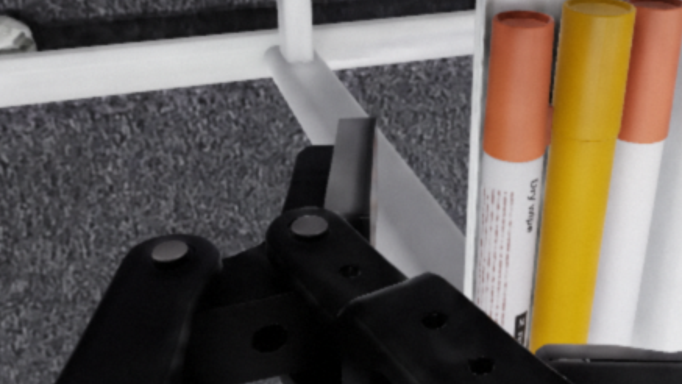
Prompt: what is distance of the yellow-orange marker @ (567, 214) to the camera
Answer in centimetres.
Response: 25.5

Prompt: what is distance of the white marker @ (504, 275) to the camera
Answer in centimetres.
Response: 26.0

Prompt: what is distance of the spot at (225, 49) to the camera
Answer in centimetres.
Response: 91.5

Prompt: what is distance of the spot at (678, 49) to the camera
Answer in centimetres.
Response: 23.8

Prompt: what is distance of the spot at (448, 52) to the camera
Answer in centimetres.
Response: 98.8

Prompt: what is distance of the spot at (570, 167) to the camera
Answer in centimetres.
Response: 24.7

Prompt: Report the depth difference of the spot at (489, 63) with respect to the spot at (567, 348). Answer in centimetres.
Response: 14.1

